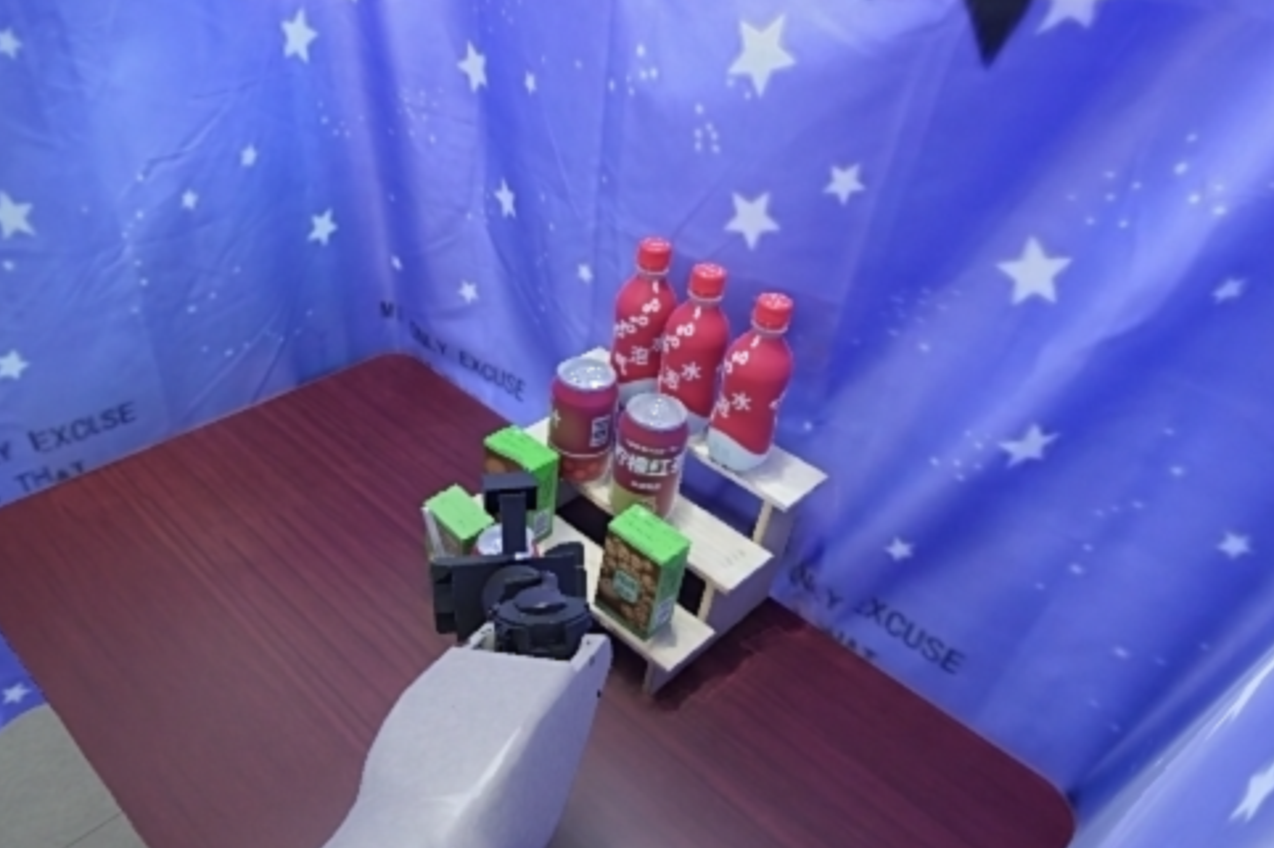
Does the width of the green drink carton at (x=635, y=558) exceed 170 mm?
no
Please estimate how far the red can at (x=646, y=442) lies from the red bottle at (x=767, y=373). Give it in millimeters.
118 mm
